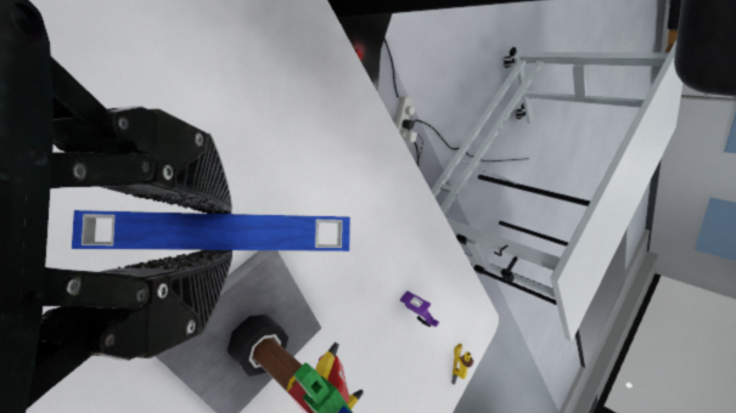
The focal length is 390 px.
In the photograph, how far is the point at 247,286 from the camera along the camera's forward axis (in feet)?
1.110

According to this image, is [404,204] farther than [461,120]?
No

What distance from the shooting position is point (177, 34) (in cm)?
26.2

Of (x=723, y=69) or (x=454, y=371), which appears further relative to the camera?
(x=454, y=371)

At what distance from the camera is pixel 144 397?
31.3cm

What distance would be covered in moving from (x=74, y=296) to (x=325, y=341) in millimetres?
393

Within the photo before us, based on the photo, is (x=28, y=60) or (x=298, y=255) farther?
(x=298, y=255)

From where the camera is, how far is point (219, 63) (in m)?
0.287

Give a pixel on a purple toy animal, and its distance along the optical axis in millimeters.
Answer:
(406, 298), 546 millimeters

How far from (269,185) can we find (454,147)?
174.1 centimetres

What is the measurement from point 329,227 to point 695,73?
38.7 cm

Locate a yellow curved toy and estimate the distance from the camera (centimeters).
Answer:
[326,363], 27.8 centimeters

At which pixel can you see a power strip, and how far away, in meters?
(405, 103), 1.575 meters

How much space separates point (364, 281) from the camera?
48.1 cm

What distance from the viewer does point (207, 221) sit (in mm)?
190

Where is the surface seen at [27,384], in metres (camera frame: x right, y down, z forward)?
(-0.057, 0.030, 0.064)

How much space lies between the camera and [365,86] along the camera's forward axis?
39.7cm

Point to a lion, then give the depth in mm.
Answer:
[467, 360], 717 mm

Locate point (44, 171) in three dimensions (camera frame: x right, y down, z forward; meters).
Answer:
(-0.057, -0.006, 0.068)

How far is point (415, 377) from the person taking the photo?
0.648 metres

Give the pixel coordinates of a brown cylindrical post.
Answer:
(268, 356)

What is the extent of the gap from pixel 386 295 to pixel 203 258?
0.377m
